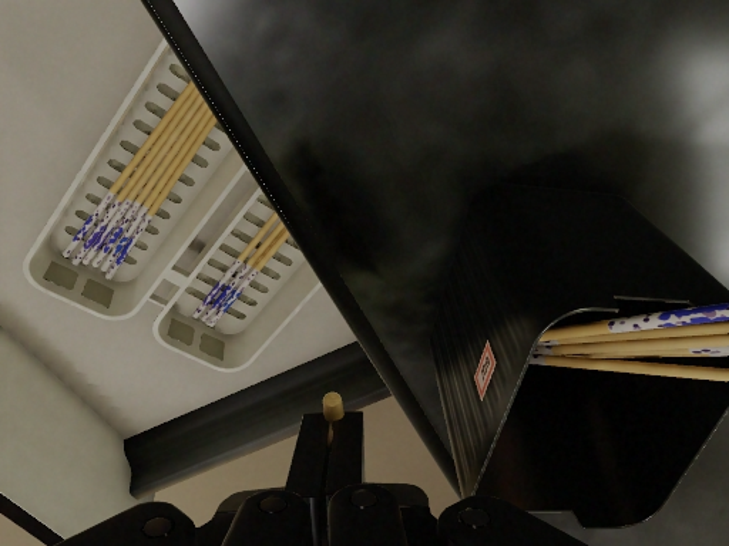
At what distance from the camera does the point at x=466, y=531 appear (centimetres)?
10.4 centimetres
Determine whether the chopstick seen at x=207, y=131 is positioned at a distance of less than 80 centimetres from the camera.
yes
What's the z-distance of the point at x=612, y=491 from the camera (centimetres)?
37.8 centimetres
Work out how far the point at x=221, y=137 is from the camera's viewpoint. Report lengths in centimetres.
53.4 centimetres
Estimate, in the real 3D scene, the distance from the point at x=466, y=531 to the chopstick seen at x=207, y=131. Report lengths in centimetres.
46.6 centimetres
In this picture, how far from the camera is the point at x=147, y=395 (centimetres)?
69.3 centimetres
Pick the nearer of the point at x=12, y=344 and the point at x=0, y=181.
the point at x=0, y=181
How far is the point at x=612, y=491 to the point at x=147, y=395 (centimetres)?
48.1 centimetres
